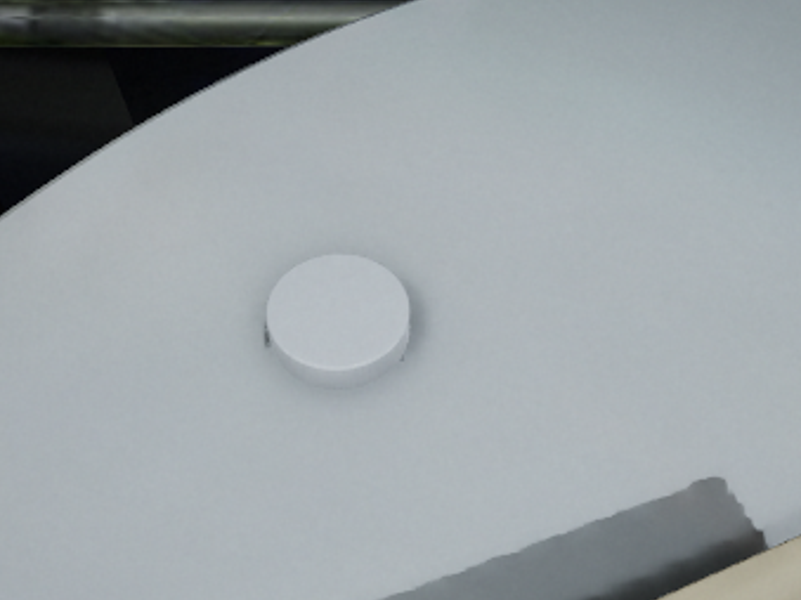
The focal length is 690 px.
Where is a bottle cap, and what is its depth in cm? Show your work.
Position in the image: (331, 322)
Edge pixels: (264, 321), (410, 321)
Size in the image = 410 - 264 = 146 px
Actual size ≈ 4.0 cm
Depth = focal length × actual size / size in the image = 690 × 4.0 / 146 = 18.9 cm
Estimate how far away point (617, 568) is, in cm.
16.6
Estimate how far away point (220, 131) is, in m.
0.247
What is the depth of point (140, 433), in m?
0.178
